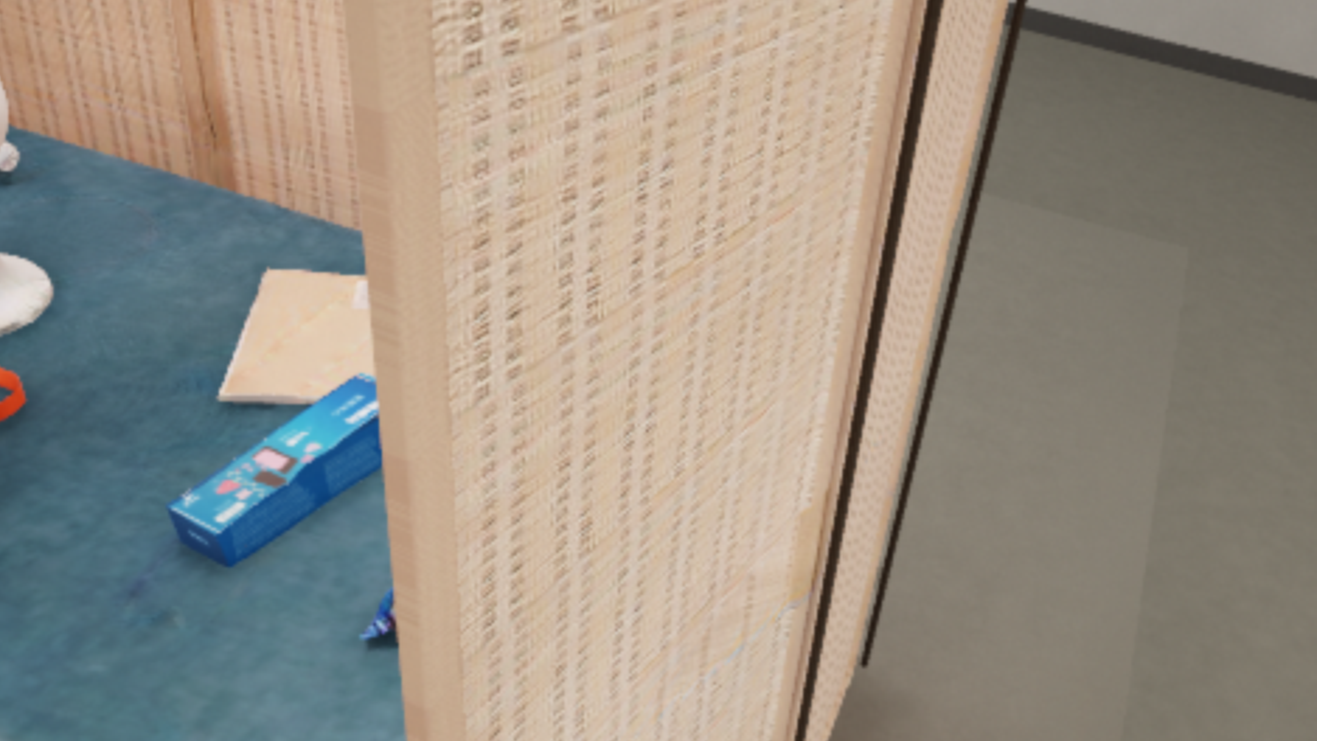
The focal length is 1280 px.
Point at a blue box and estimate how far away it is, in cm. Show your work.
Pixel: (293, 475)
Opposite edges: (264, 438), (314, 512)
Size in pixels = √((314 - 264)² + (512 - 438)²) = 89 px
True size ≈ 7.3 cm
Distance = focal length · true size / size in pixels = 1280 · 7.3 / 89 = 105.0 cm
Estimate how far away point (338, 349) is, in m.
1.224
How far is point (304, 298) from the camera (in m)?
1.278
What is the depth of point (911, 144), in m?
0.975
